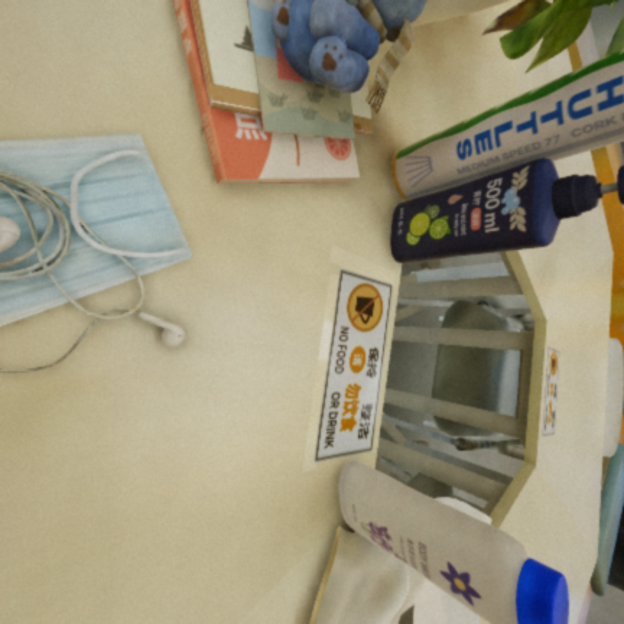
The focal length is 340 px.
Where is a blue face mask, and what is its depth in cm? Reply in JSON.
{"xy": [143, 237], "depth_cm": 24.2}
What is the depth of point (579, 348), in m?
0.955
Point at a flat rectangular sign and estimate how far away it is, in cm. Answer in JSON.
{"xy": [341, 418], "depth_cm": 36.9}
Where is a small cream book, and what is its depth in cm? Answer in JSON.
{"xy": [227, 51], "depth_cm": 26.1}
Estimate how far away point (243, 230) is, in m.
0.294
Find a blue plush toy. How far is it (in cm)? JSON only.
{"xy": [335, 26], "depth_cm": 23.7}
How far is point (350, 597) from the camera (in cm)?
34.3
